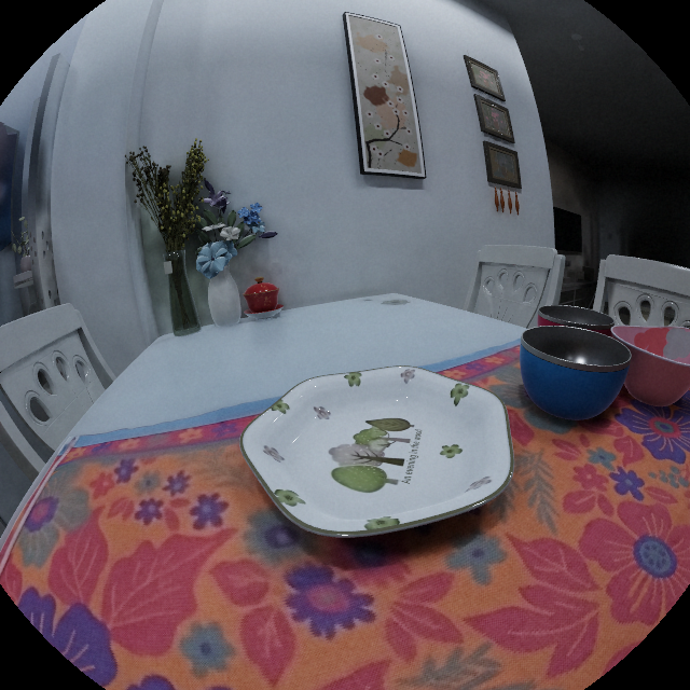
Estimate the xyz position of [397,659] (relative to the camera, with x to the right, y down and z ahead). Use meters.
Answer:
(0.023, 0.137, 0.070)

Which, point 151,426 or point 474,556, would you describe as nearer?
point 474,556

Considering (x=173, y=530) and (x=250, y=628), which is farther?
(x=173, y=530)

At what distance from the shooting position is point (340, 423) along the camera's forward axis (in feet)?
0.84

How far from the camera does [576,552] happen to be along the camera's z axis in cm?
9.5

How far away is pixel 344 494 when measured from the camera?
17.2 centimetres

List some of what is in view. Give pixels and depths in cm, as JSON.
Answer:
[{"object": "artificial flowers", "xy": [220, 254], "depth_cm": 68.1}, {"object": "green glass vase", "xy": [183, 298], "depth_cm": 67.6}, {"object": "white hexagonal plate", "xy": [370, 460], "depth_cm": 20.3}, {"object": "white vase", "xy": [219, 303], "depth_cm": 71.9}, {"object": "dried yellow flowers", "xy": [179, 229], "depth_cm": 64.7}, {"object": "blue steel bowl", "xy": [595, 375], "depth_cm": 17.2}]

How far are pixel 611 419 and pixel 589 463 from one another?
82mm

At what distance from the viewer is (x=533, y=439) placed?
202 millimetres

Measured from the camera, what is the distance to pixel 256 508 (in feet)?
0.55

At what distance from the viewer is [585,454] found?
16.7 centimetres

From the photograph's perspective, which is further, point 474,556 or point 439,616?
point 474,556

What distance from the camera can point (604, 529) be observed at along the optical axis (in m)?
0.10

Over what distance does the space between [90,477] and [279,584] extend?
217 millimetres

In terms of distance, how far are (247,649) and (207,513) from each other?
10.2 cm

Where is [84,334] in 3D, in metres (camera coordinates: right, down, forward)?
(-0.588, -0.023, 0.466)

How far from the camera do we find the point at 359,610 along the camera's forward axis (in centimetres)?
9.8

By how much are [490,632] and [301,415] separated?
0.704 ft
